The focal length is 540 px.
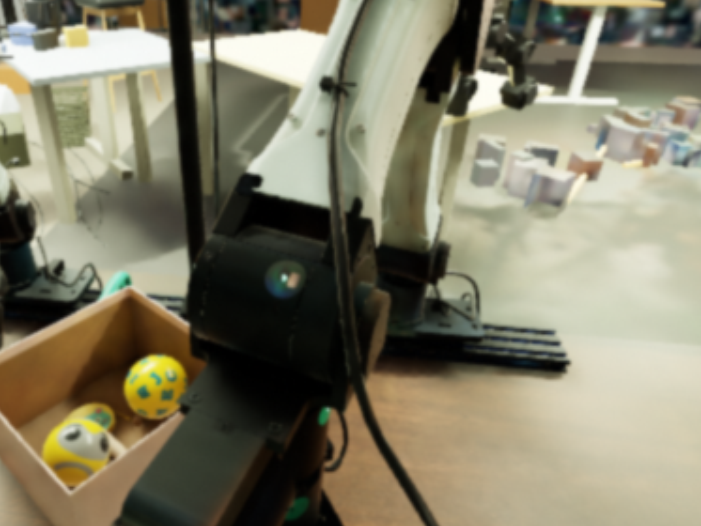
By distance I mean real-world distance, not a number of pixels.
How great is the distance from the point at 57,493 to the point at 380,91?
0.369m

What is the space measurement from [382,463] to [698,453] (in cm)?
32.1

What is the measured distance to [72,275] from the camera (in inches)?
26.46

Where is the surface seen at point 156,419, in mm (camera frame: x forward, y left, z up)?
(548, 205, -166)

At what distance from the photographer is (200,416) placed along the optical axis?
0.727 feet

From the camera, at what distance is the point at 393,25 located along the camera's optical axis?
274 millimetres

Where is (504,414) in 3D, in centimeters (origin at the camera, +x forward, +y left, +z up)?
(62.0, -16.2, -16.3)

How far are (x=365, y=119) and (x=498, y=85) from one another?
5.870 feet

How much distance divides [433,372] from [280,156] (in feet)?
1.545

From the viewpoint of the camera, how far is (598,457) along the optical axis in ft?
1.926

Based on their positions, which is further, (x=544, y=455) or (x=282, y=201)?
(x=544, y=455)

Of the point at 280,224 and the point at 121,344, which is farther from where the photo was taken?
the point at 121,344

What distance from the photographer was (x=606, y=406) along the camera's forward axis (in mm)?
648

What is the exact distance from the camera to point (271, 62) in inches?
79.43

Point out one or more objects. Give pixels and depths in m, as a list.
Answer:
- yellow ball (145,389): 0.512 m

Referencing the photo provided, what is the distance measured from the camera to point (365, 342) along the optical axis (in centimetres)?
22.0

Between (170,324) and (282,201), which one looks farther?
(170,324)

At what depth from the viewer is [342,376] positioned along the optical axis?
9.09 inches
